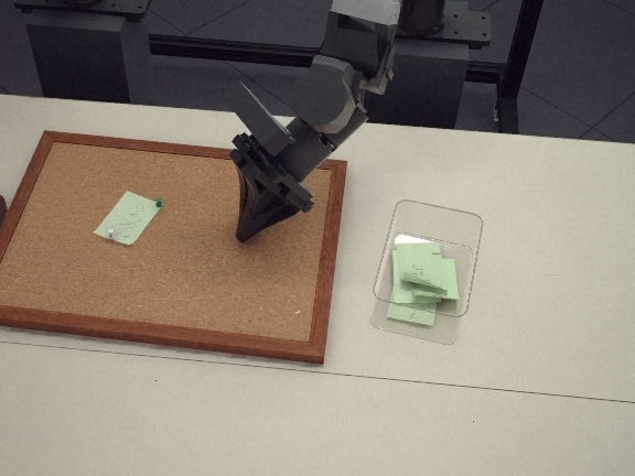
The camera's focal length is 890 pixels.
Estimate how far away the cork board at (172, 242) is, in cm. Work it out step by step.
Real size ≈ 39.8 cm
Edge pixels: (2, 223), (336, 262)
Size in pixels = sqrt((336 - 2)^2 + (262 - 223)^2) = 336 px
Depth = focal length * real size / size in pixels = 890 * 39.8 / 336 = 105.4 cm
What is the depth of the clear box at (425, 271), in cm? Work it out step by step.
Real size ≈ 10.2 cm
Edge pixels: (380, 261), (472, 282)
Size in pixels = sqrt((472 - 380)^2 + (282 - 261)^2) = 94 px
Depth = focal length * real size / size in pixels = 890 * 10.2 / 94 = 96.6 cm
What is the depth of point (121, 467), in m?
0.87
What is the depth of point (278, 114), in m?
2.36
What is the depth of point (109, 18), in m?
1.30
